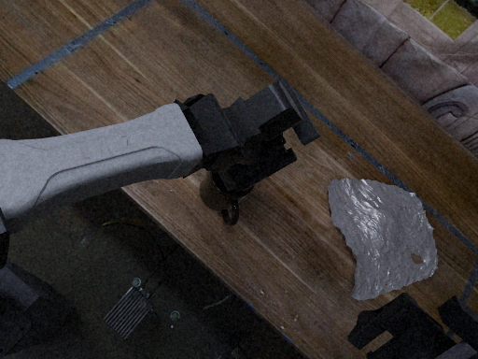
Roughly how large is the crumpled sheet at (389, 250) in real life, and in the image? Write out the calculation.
Physical size ≈ 25.5 cm
Endpoints: (371, 180), (399, 289)
Apparent size = √((399 − 371)² + (289 − 180)²) = 113 px
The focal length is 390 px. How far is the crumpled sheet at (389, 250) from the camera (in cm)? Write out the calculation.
Depth = focal length × physical size ÷ apparent size = 390 × 25.5 ÷ 113 = 88.0 cm
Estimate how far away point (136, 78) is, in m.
0.847
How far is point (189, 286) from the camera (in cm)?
155.6
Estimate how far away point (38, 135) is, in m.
1.571
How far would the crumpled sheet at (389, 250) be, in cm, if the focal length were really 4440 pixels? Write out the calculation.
Depth = focal length × physical size ÷ apparent size = 4440 × 25.5 ÷ 113 = 1001.9 cm
